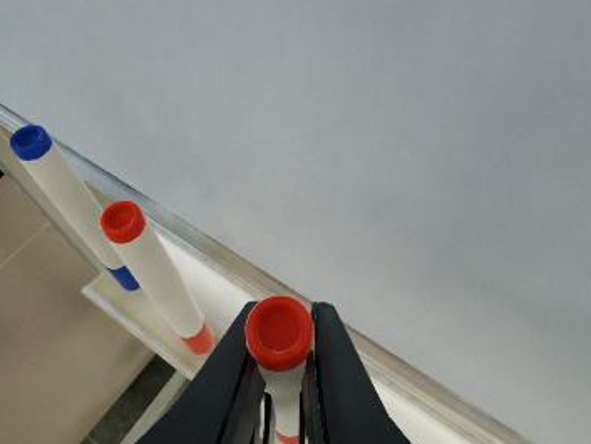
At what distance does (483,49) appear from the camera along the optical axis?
0.061 m

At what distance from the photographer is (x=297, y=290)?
0.624 feet

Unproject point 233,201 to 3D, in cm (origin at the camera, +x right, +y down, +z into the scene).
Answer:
(-2.0, -0.9, 15.9)

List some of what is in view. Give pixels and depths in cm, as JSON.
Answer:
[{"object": "white marker", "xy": [123, 216], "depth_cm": 12.5}]

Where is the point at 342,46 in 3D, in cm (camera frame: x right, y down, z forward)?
(0.8, -3.0, 7.6)

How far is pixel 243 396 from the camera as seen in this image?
67mm

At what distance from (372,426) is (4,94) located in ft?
0.811

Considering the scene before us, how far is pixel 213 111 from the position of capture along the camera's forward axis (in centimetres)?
12.0

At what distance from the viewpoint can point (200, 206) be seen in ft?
0.604

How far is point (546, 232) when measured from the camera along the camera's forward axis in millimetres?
83

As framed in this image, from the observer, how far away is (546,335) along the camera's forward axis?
0.109 meters

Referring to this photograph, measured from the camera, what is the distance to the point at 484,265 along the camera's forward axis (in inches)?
4.02
